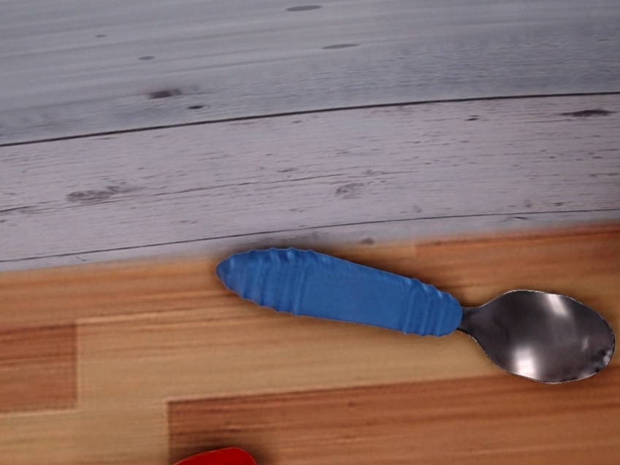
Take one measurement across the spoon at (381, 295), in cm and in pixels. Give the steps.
True size ~ 13.5 cm
Edge pixels: (227, 257), (613, 353)
Size in pixels = sqrt((613 - 227)**2 + (353 - 257)**2) = 398 px
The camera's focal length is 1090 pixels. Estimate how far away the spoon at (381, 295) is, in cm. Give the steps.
Distance from the camera = focal length * true size / size in pixels = 1090 * 13.5 / 398 = 37.0 cm
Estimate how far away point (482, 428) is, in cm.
36.9
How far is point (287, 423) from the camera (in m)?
0.370
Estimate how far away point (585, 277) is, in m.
0.383
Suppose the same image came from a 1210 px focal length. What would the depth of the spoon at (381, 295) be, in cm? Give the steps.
Distance from the camera = focal length * true size / size in pixels = 1210 * 13.5 / 398 = 41.0 cm
